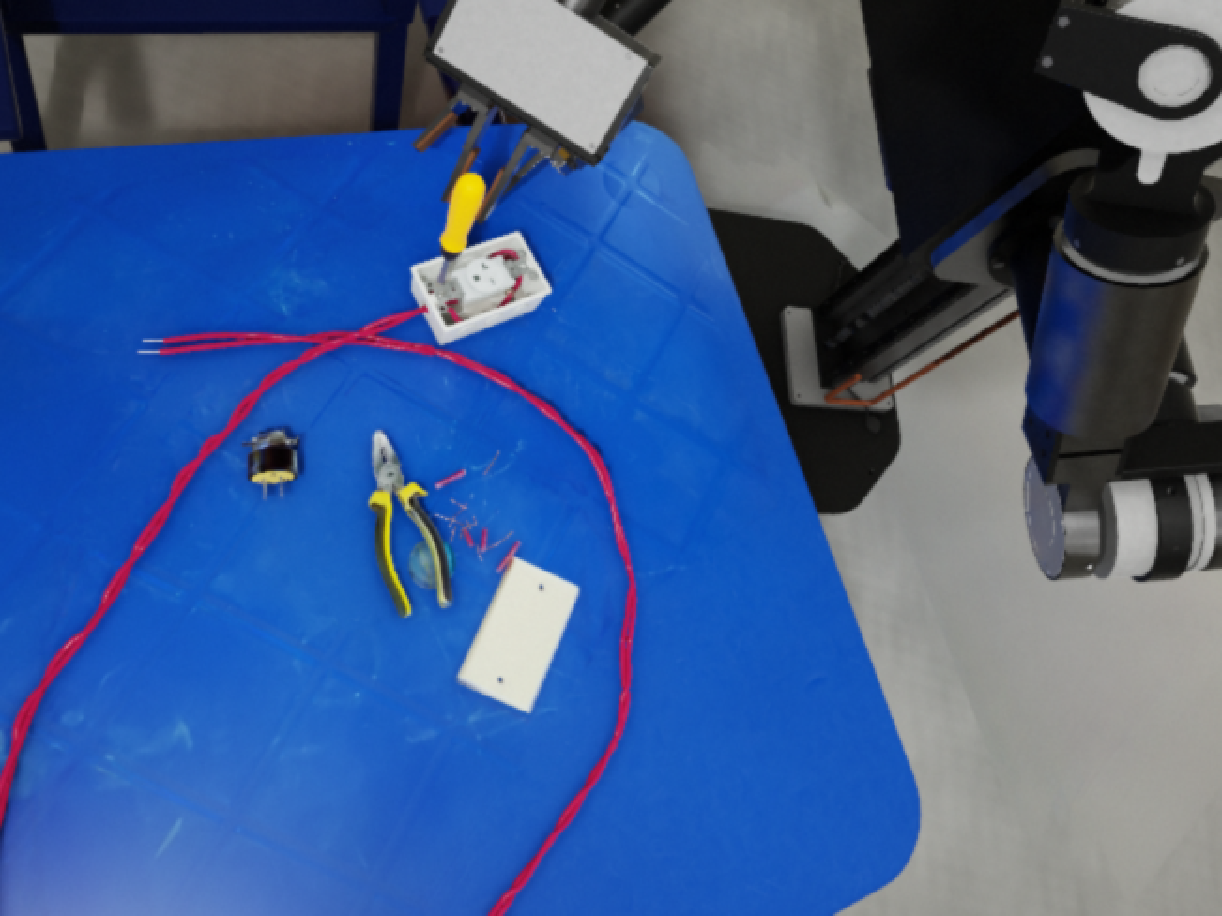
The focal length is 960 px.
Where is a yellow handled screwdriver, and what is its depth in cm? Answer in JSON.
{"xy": [460, 207], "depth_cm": 71.5}
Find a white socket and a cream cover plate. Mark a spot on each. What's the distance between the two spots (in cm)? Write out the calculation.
White socket: at (460, 284), depth ≈ 86.7 cm
Cream cover plate: at (511, 646), depth ≈ 81.5 cm
Difference across the image ≈ 31.9 cm
Depth difference = 86.7 − 81.5 = 5.2 cm
Straight-line distance = √(difference across the image² + depth difference²) = √(31.9² + 5.2²) = 32.3 cm
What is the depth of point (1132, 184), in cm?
53.2
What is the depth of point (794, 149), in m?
2.20
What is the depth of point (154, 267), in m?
0.81
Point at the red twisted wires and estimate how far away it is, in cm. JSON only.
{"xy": [154, 526], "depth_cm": 74.0}
